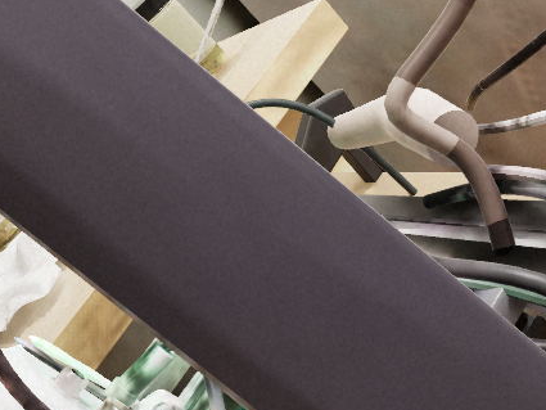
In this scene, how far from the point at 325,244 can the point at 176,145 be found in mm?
40

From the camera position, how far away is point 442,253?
1.130ft

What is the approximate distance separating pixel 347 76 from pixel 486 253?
953 mm

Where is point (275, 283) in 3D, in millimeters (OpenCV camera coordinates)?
(1, 17, 167)

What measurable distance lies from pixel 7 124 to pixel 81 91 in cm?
1.6

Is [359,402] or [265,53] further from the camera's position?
[265,53]

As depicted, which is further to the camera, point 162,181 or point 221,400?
point 221,400

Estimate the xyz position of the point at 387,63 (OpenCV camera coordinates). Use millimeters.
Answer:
(174, -216, 1156)

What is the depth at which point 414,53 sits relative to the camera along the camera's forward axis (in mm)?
308

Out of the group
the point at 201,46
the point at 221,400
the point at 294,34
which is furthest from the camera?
the point at 201,46

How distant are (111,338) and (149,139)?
508 mm

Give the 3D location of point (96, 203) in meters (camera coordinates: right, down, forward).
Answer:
(-0.036, 0.000, 0.157)

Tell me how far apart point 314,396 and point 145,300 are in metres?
0.04

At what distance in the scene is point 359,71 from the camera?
1215mm

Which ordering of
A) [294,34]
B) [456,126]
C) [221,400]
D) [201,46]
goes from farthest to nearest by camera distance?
[201,46]
[294,34]
[456,126]
[221,400]

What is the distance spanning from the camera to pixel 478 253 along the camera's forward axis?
32.6cm

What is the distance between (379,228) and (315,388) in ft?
0.13

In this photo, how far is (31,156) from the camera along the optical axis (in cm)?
15.4

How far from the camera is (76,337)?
626 millimetres

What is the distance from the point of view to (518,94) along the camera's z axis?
1.04m

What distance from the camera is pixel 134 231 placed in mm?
159

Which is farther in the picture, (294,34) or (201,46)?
(201,46)

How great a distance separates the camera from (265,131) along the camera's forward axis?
0.17 m
